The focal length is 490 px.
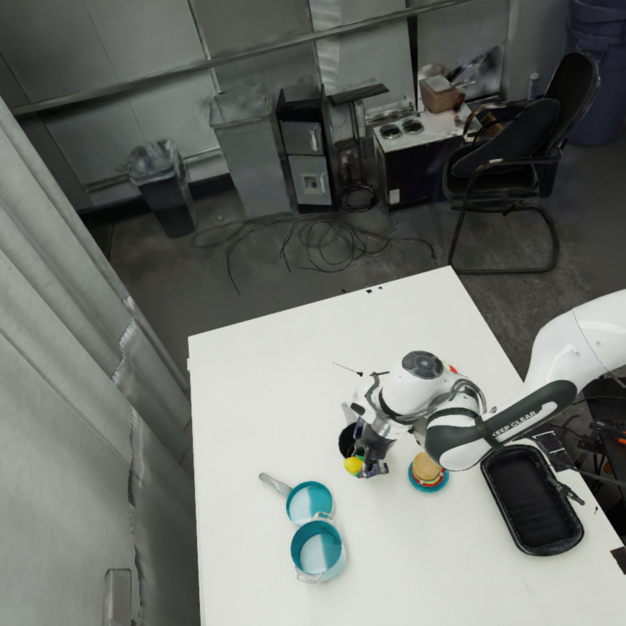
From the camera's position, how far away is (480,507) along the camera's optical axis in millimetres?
1119

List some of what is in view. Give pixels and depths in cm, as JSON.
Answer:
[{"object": "teal frying pan", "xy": [302, 510], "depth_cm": 118.6}, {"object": "teal pot", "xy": [321, 559], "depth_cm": 110.1}, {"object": "black backpack", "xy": [520, 130], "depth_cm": 232.2}, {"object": "black chair", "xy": [483, 189], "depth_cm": 244.4}]

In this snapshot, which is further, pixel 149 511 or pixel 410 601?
pixel 149 511

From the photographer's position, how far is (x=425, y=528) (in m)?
1.110

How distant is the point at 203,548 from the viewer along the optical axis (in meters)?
1.168

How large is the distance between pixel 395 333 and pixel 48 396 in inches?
37.21

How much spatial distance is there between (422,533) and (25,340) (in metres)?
0.988

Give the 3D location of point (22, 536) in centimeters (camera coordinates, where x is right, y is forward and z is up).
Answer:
(-49.4, 84.5, -38.2)

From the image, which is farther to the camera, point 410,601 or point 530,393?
point 410,601

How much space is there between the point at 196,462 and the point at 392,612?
24.49 inches

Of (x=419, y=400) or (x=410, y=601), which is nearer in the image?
(x=419, y=400)

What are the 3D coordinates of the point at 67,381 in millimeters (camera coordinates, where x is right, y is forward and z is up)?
(-603, 1228, -169)

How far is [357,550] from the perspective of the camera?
1.104 meters

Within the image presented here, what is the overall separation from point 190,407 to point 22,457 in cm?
146.2

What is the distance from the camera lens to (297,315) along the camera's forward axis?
5.365 feet

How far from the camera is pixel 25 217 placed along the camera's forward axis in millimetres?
1416

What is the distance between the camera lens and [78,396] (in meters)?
1.261

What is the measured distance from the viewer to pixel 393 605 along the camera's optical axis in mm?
1016
